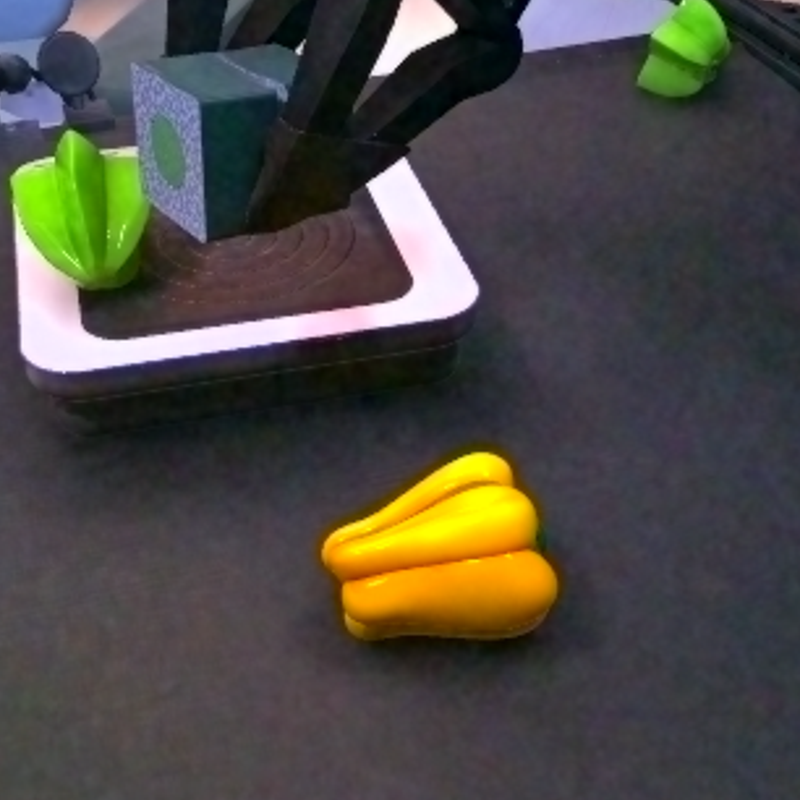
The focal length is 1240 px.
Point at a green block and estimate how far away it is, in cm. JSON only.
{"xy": [220, 132], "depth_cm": 30.4}
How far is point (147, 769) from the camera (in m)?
0.317
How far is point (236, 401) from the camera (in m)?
0.420
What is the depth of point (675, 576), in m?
0.371
